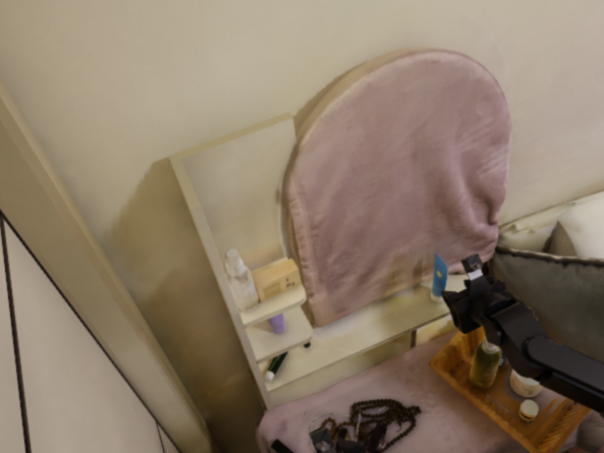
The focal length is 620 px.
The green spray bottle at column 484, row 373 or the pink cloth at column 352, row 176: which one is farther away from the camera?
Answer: green spray bottle
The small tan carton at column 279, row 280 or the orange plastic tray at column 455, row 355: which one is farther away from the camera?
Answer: orange plastic tray
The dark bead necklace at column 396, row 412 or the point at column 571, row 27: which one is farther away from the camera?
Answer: dark bead necklace at column 396, row 412
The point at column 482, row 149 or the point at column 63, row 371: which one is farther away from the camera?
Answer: point at column 482, row 149
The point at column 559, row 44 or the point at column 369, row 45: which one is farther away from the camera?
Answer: point at column 559, row 44
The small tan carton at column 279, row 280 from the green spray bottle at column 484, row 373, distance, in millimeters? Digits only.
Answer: 472
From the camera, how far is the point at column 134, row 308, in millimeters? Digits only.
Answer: 1029
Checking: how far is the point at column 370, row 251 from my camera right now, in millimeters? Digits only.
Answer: 1139
